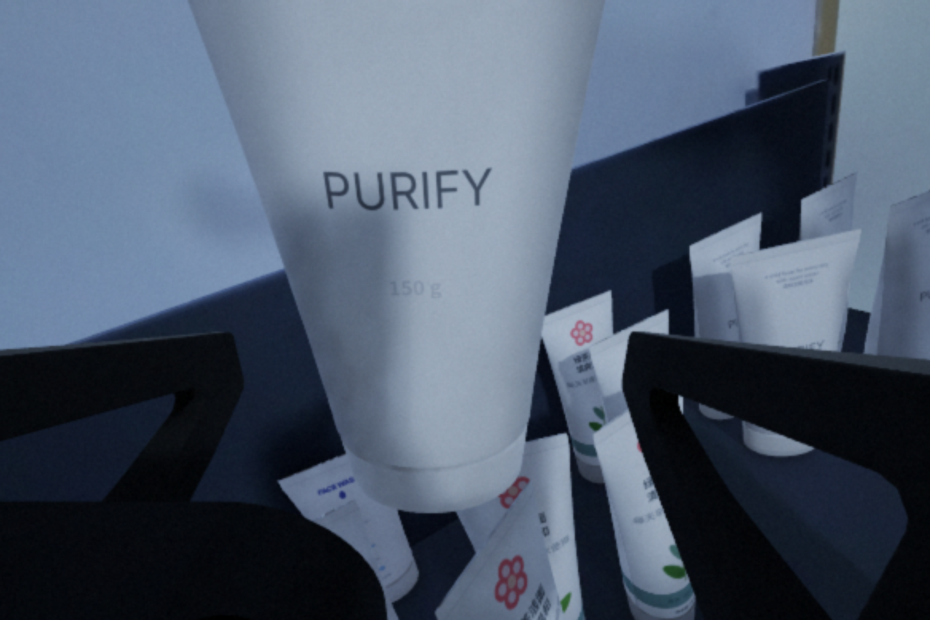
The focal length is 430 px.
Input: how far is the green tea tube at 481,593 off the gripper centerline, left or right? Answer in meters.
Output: right by 0.013 m
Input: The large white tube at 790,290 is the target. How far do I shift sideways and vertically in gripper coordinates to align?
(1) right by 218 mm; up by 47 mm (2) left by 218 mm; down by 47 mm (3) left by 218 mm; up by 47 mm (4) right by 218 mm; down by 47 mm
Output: 4
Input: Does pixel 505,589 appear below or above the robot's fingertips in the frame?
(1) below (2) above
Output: 1
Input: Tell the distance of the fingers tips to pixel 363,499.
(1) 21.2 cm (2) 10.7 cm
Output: 1
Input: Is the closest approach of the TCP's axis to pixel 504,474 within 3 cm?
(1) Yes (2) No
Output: 2
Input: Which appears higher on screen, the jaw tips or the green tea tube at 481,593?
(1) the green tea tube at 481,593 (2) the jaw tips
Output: 2
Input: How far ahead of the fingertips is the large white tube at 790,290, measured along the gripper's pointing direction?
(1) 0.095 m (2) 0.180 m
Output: 2
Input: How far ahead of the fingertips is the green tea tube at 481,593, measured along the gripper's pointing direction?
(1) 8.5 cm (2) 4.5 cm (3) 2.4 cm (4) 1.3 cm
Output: 4
